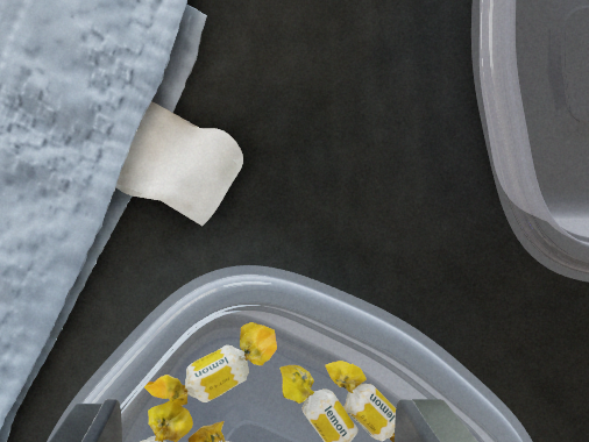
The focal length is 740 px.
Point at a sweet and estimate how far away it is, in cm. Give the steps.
Location: (323, 410)
Edge pixels: (314, 427), (343, 406)
Size in the image = √((343 - 314)² + (427 - 406)²) = 36 px
Actual size ≈ 1.5 cm
Distance from the camera = focal length × actual size / size in the image = 740 × 1.5 / 36 = 30.8 cm
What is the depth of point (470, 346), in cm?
32.5
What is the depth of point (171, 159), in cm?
29.4
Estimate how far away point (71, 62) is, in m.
0.282
